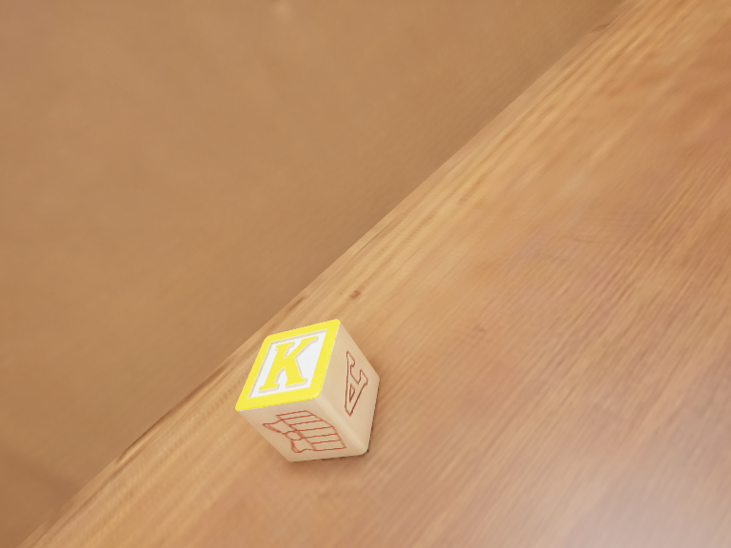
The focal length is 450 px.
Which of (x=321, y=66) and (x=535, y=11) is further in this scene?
(x=535, y=11)

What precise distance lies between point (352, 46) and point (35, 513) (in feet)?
0.810

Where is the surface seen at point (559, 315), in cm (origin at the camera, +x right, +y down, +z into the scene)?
(6.2, 1.3, 14.5)

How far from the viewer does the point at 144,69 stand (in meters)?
0.172

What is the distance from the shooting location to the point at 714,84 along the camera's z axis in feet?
0.660

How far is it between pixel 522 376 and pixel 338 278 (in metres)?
0.111

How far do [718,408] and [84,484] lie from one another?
0.228 m

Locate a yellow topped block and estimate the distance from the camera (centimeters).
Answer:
(294, 393), 12.7 centimeters

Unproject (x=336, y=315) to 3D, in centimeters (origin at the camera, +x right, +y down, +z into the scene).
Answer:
(-1.3, 1.8, 20.0)

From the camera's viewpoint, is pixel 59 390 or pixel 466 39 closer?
pixel 59 390

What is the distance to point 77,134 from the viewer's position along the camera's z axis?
0.165 meters

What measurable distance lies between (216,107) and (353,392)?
13.1cm

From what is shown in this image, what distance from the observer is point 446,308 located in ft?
0.560

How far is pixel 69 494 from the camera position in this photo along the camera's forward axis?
192 mm

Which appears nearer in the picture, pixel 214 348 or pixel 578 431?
pixel 578 431

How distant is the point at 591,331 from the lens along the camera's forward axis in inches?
5.30

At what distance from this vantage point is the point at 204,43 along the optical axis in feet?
0.596

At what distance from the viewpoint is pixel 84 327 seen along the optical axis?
0.180 meters
